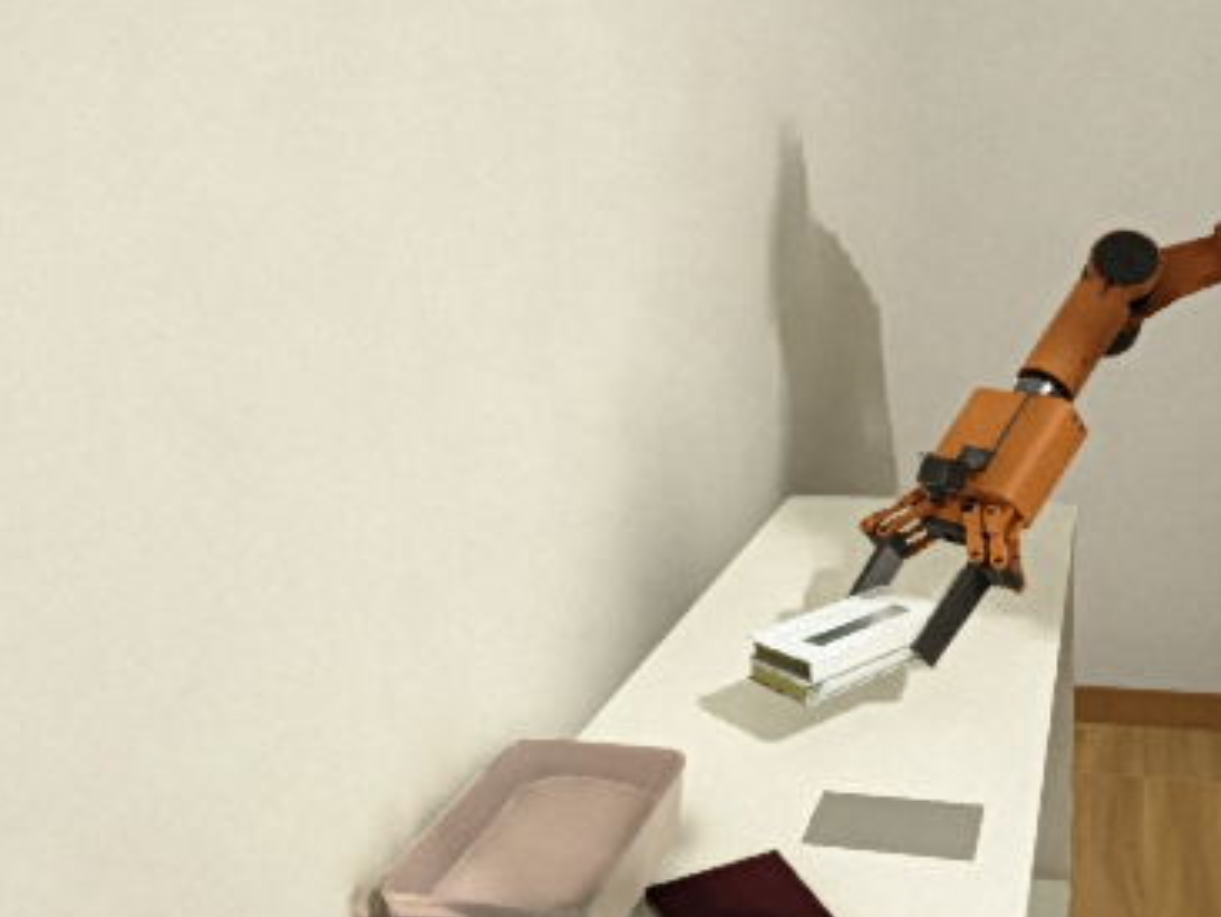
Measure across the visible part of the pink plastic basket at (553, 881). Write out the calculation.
Physical span: about 12.2 cm
Opposite edges: (408, 849), (655, 872)
Span in the image = sqrt((655 - 408)^2 + (872 - 849)^2) = 248 px
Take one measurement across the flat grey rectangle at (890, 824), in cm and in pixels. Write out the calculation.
Physical span: about 9.1 cm
Opposite edges: (809, 816), (979, 833)
Span in the image = sqrt((979 - 809)^2 + (833 - 816)^2) = 171 px
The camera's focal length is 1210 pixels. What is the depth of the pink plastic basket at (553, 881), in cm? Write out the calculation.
Depth = focal length * physical span / span in the image = 1210 * 12.2 / 248 = 59.5 cm
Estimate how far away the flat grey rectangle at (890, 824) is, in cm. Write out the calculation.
Depth = focal length * physical span / span in the image = 1210 * 9.1 / 171 = 64.4 cm
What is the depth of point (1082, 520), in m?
2.087
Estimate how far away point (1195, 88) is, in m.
1.830
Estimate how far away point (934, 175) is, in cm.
197.9
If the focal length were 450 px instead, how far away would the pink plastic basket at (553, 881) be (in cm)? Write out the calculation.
Depth = focal length * physical span / span in the image = 450 * 12.2 / 248 = 22.1 cm
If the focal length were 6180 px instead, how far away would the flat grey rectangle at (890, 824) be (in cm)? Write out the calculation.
Depth = focal length * physical span / span in the image = 6180 * 9.1 / 171 = 328.9 cm
